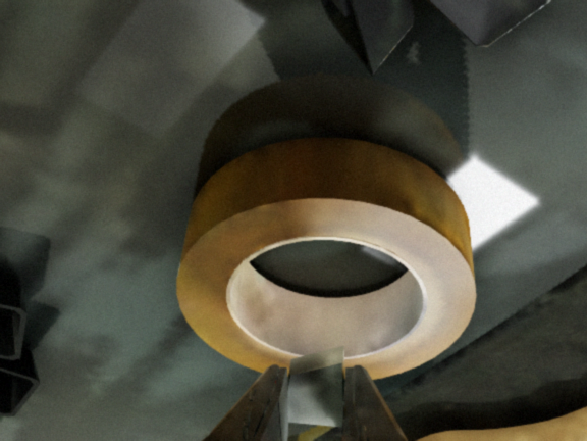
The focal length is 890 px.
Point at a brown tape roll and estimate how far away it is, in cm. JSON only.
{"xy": [273, 323], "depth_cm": 16.4}
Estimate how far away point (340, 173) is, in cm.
13.7
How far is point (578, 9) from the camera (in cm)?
12.7
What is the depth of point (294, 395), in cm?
14.5
